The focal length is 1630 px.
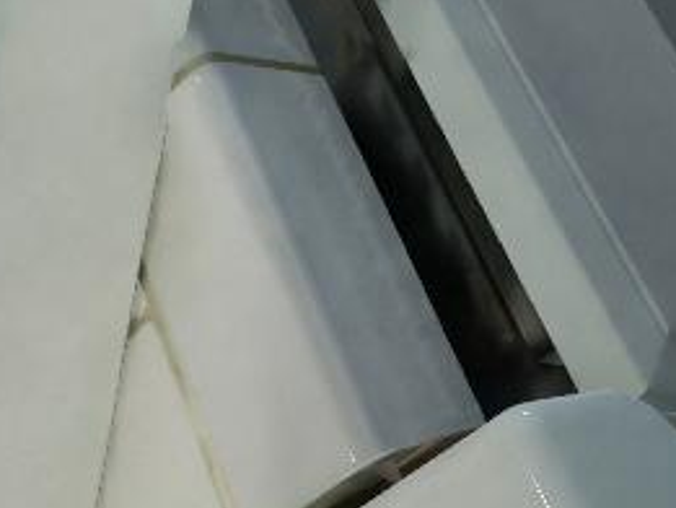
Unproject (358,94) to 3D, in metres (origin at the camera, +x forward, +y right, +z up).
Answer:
(0.450, 0.006, 0.044)

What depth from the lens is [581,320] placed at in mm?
367

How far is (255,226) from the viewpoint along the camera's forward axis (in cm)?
35.0

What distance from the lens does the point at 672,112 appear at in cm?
47.2

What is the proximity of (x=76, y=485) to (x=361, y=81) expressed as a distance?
0.465 ft

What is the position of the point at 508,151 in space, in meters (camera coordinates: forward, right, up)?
(0.382, 0.039, 0.024)

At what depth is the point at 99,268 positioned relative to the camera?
1.232 ft

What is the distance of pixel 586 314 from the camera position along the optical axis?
366 mm

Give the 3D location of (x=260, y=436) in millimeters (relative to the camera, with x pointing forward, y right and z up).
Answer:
(346, -16, -38)

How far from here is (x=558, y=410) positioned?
1.018 ft

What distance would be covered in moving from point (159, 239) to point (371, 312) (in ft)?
0.17

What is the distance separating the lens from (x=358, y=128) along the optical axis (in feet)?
1.47

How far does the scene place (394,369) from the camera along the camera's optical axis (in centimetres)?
35.0

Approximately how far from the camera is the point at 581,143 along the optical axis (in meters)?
0.40
